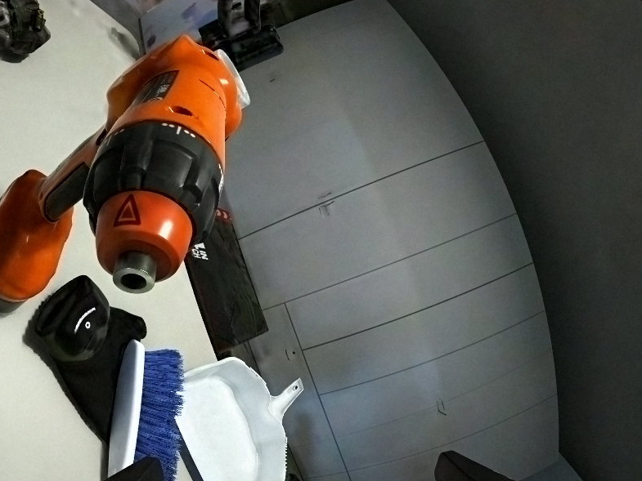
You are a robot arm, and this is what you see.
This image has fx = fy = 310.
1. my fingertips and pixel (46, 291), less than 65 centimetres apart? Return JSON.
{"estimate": true}
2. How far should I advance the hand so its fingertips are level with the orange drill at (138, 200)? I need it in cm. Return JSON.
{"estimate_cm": 0.8}
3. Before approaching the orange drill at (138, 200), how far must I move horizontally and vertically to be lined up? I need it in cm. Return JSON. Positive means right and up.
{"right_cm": -4.5, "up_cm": 8.1}
